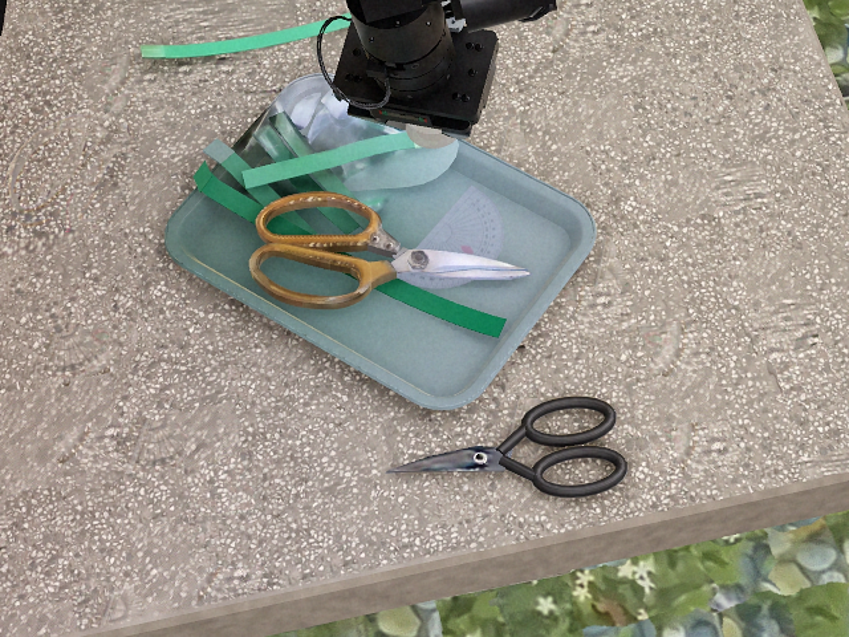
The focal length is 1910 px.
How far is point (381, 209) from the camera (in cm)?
145.2
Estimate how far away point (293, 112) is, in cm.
148.9
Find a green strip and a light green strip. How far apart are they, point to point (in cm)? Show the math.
Green strip: pixel (458, 315), depth ≈ 139.4 cm
Light green strip: pixel (163, 53), depth ≈ 152.4 cm
Gap across the image ≈ 31.3 cm
Depth gap = 152.4 − 139.4 = 13.0 cm
Straight-line distance = √(gap across the image² + depth gap²) = √(31.3² + 13.0²) = 33.9 cm
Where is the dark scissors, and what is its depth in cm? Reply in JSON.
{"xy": [480, 457], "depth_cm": 133.1}
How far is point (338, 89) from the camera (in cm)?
128.1
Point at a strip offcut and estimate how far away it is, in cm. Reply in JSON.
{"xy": [271, 138], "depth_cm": 147.2}
